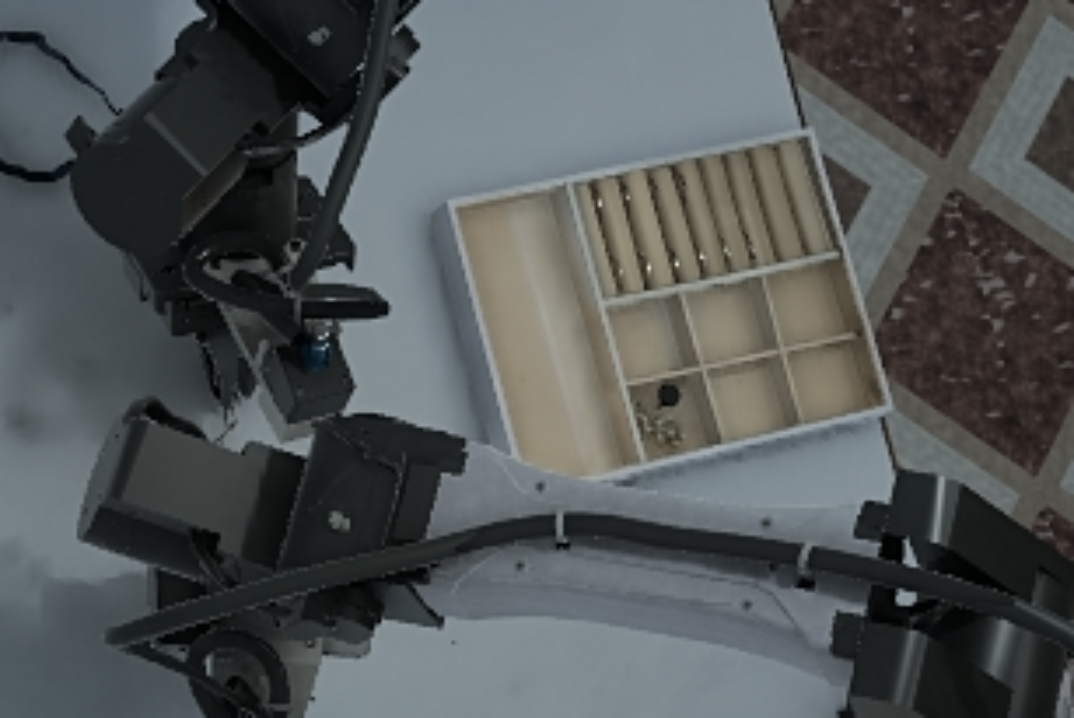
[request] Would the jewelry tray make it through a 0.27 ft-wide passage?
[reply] no
